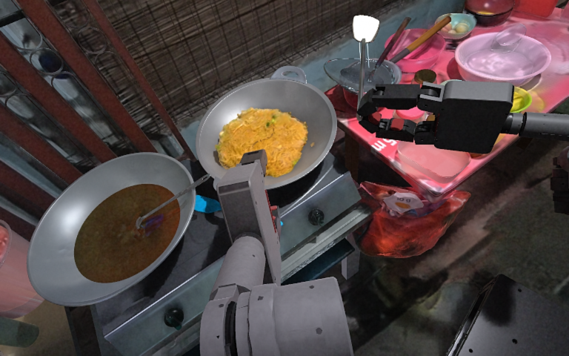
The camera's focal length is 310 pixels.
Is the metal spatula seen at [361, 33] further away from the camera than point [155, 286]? yes
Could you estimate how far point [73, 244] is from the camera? 770 mm
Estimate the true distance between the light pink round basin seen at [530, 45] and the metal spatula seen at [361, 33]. 659 mm
